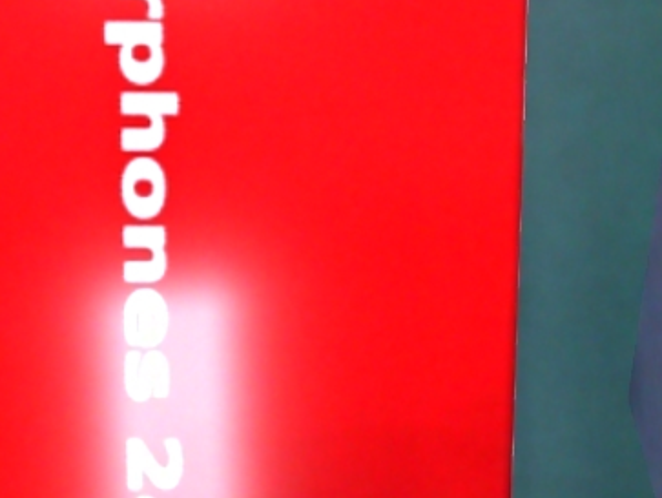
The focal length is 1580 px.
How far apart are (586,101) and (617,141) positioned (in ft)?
0.04

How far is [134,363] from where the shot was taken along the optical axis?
0.15 metres

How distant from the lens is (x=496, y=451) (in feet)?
0.50

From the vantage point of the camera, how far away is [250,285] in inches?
5.79

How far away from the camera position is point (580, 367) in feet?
1.19

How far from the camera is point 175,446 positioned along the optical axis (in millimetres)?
151

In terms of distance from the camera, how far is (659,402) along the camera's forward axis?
0.14 metres

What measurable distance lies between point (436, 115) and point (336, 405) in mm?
29

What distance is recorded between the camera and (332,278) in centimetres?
14.7

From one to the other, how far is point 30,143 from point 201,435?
3.2 centimetres

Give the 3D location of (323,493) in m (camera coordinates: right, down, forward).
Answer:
(-0.001, 0.023, 0.152)

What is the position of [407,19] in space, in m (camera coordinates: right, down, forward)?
(0.007, -0.021, 0.141)

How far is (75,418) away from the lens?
150 millimetres

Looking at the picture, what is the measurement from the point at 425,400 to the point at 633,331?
219 millimetres

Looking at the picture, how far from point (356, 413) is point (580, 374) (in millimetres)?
220

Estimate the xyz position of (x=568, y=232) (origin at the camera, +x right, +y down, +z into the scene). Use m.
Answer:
(0.054, -0.004, 0.362)

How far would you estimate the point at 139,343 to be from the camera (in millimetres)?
148
